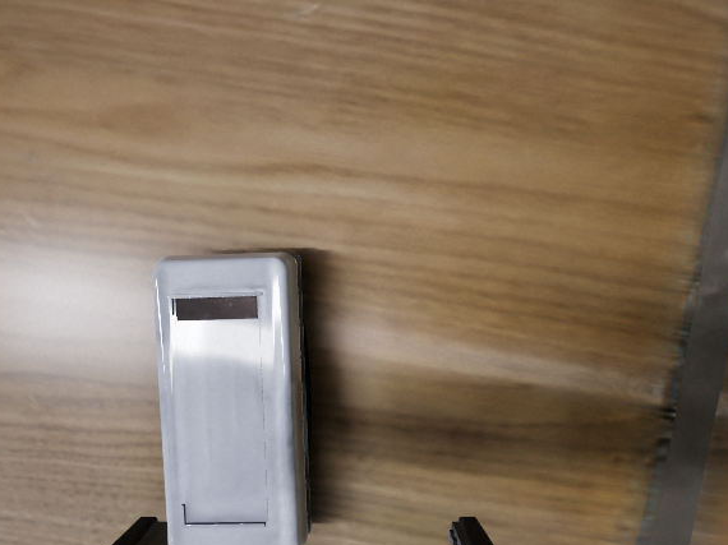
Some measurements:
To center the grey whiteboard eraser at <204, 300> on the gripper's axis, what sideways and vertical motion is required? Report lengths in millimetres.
Left 40 mm and up 64 mm
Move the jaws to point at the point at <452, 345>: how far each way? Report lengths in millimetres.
Right 51 mm and up 44 mm
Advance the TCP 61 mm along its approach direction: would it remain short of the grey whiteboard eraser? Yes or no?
No
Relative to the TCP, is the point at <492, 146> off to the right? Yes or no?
Yes
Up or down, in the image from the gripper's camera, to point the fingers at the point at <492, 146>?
Up
